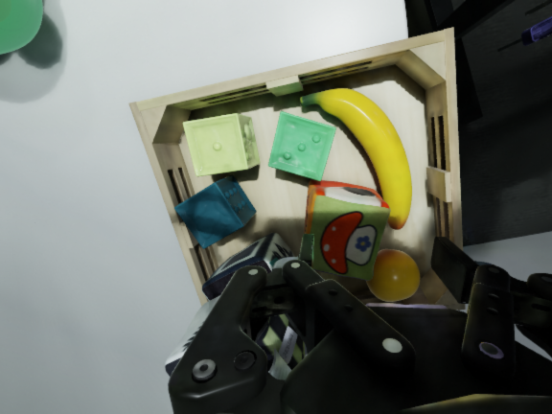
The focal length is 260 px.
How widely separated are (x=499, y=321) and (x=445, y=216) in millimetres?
224

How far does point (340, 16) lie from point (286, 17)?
0.056m

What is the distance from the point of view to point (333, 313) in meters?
0.080

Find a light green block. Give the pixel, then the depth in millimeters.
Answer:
(222,154), 263 millimeters

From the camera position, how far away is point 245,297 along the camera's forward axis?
3.86 inches

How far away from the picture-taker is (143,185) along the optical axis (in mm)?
351

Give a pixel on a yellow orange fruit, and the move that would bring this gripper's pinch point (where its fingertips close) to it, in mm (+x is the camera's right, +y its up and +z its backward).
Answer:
(393, 281), offset (66, -56, -99)

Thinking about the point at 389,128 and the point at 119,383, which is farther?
the point at 119,383

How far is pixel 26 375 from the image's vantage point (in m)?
0.486

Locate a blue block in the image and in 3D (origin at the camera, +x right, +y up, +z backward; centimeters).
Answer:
(225, 208), at (-4.8, -0.1, -27.8)

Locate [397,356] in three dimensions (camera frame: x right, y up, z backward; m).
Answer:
(0.031, -0.038, -0.062)

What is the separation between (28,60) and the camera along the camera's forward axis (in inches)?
13.11

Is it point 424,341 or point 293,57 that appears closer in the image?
point 424,341

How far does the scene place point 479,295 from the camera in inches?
3.17

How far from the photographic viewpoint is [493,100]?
84.3 cm

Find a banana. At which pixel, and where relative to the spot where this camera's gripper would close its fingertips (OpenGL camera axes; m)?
[390,157], offset (0.054, 0.075, -0.082)

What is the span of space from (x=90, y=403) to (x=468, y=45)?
1.381 m

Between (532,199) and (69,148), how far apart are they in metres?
1.407

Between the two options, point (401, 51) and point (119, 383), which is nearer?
point (401, 51)

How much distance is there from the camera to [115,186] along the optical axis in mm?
358

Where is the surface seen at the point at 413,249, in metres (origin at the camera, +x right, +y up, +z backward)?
(0.176, -0.054, -0.302)
